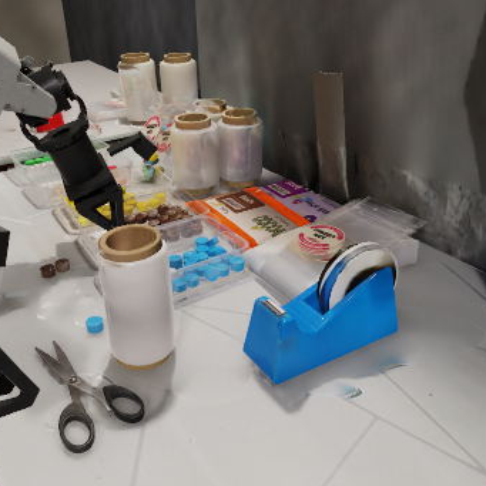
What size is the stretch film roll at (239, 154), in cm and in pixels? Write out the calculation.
Physical size ~ 13.7 cm
Opposite edges: (239, 108), (239, 188)
Size in the image = 188 - 108 = 80 px
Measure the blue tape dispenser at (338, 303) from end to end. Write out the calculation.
Physical size ~ 17.4 cm
Opposite edges: (243, 346), (397, 277)
Size in the image = sqrt((397 - 243)**2 + (346 - 277)**2) = 169 px
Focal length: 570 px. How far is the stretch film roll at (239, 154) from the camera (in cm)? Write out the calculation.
Distance from the camera = focal length * physical size / size in the image = 570 * 13.7 / 80 = 97.6 cm
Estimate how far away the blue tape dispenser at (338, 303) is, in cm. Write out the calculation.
Distance from the camera = focal length * physical size / size in the image = 570 * 17.4 / 169 = 58.7 cm
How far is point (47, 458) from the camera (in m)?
0.490
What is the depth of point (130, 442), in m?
0.501
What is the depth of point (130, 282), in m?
0.530
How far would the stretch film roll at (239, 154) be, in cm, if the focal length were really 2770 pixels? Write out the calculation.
Distance from the camera = focal length * physical size / size in the image = 2770 * 13.7 / 80 = 474.4 cm
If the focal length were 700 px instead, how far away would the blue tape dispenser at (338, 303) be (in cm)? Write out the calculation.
Distance from the camera = focal length * physical size / size in the image = 700 * 17.4 / 169 = 72.1 cm
